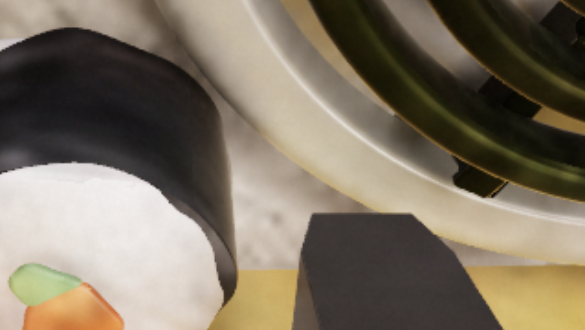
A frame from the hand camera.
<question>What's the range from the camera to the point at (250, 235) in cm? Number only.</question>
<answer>21.9</answer>
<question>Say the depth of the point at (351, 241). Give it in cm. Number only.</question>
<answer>16.3</answer>
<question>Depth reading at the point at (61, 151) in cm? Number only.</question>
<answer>17.6</answer>
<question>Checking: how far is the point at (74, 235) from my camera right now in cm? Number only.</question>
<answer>17.8</answer>
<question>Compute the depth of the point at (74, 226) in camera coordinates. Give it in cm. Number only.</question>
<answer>17.7</answer>
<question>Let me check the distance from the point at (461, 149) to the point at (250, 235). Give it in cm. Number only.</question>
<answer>4.3</answer>
